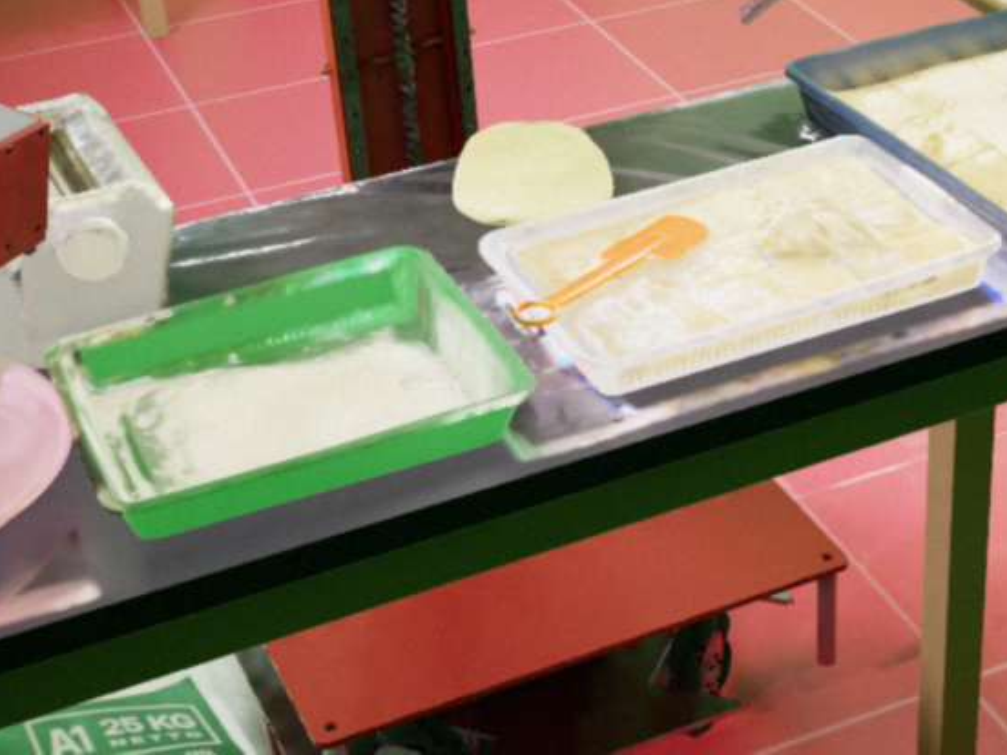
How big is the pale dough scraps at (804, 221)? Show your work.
Real span ≈ 8.5 cm
Opposite edges: (753, 214), (877, 233)
Apparent span = √((877 − 753)² + (233 − 214)²) = 125 px
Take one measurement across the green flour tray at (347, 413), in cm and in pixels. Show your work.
Real span ≈ 25.9 cm
Opposite edges: (76, 447), (495, 328)
Apparent span = √((495 − 76)² + (447 − 328)²) = 436 px
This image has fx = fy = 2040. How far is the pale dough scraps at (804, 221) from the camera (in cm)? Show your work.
Distance = focal length × real span ÷ apparent span = 2040 × 8.5 ÷ 125 = 138.7 cm
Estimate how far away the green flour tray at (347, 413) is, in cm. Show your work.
Distance = focal length × real span ÷ apparent span = 2040 × 25.9 ÷ 436 = 121.2 cm
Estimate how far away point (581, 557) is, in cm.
207.9
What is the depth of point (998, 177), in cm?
146.3
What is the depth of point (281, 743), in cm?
205.4
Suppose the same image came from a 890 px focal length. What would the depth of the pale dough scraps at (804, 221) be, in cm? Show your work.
Distance = focal length × real span ÷ apparent span = 890 × 8.5 ÷ 125 = 60.5 cm
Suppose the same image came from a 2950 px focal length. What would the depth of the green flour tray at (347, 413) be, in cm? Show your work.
Distance = focal length × real span ÷ apparent span = 2950 × 25.9 ÷ 436 = 175.2 cm
